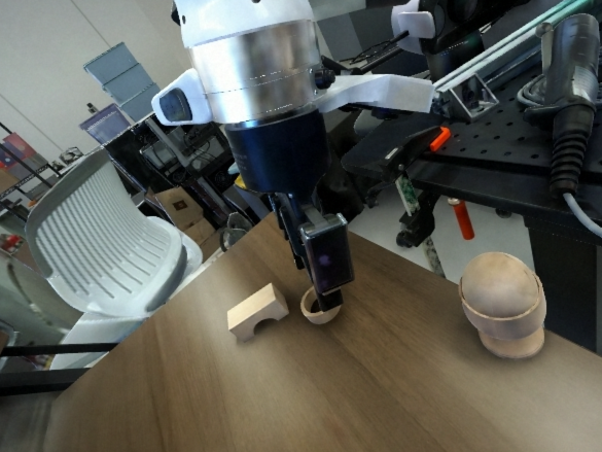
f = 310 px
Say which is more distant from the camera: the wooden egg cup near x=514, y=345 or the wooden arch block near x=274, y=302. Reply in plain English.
Looks like the wooden arch block.
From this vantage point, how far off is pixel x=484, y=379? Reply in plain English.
20.9 cm.
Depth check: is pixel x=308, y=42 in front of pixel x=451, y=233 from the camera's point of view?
Yes
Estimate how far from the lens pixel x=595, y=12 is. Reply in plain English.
Close to 37.4 cm.
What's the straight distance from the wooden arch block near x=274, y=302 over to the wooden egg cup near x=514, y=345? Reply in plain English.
My estimate is 21.8 cm.
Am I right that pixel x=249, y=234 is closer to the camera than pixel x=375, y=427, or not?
No
